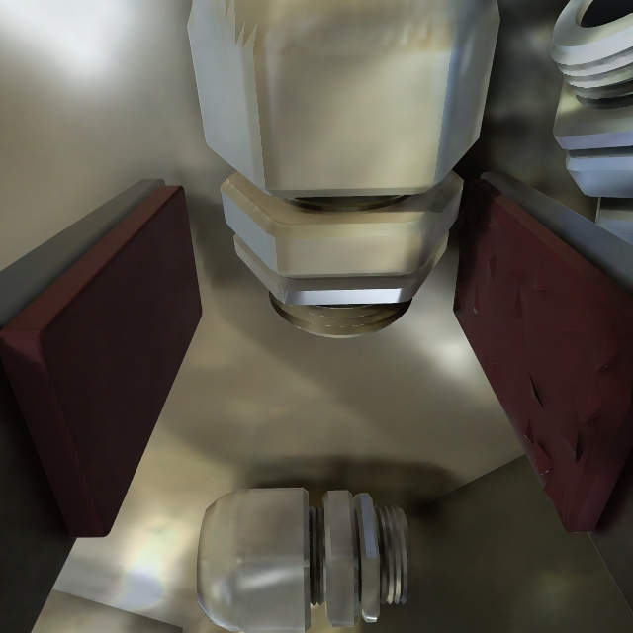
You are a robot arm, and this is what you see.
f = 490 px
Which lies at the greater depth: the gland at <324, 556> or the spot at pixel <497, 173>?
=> the gland at <324, 556>
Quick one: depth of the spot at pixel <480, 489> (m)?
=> 0.124 m
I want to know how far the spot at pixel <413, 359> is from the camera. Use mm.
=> 101 mm
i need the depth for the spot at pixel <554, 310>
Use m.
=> 0.044 m
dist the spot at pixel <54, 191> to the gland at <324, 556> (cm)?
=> 8.7 cm
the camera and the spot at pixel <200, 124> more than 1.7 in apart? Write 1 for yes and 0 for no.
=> 1
